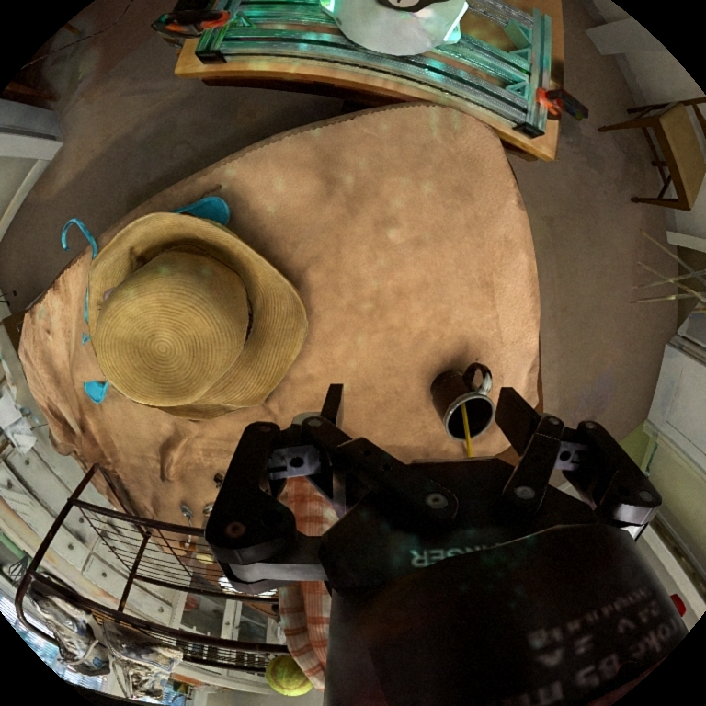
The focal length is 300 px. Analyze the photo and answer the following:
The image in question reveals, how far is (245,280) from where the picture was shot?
0.358 meters

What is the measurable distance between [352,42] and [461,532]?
47.3cm

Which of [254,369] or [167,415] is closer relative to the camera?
[254,369]

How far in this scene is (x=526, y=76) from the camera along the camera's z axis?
0.836ft

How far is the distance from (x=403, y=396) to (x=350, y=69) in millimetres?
489

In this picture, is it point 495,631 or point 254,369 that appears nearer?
point 495,631

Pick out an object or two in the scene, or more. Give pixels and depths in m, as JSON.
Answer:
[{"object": "chair", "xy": [644, 200], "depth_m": 0.925}, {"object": "brown cup", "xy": [442, 395], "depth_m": 0.399}, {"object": "drawer", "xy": [93, 574], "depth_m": 0.861}, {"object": "shoe rack", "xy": [165, 630], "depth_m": 0.202}, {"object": "straw hat", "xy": [185, 357], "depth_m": 0.279}]

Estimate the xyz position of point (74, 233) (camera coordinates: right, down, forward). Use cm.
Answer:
(-130.3, -56.2, 90.1)

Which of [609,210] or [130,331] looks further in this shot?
[609,210]

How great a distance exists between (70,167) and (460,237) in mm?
1683

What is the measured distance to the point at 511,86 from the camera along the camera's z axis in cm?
26.5

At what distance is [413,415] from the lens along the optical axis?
1.547 ft

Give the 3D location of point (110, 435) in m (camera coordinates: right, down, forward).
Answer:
(-0.478, 0.162, 0.444)

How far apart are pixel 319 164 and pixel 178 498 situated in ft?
2.188

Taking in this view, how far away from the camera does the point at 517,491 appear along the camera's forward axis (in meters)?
0.068

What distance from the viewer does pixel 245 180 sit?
12.31 inches

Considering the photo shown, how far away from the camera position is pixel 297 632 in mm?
236

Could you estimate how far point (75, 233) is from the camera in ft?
2.959
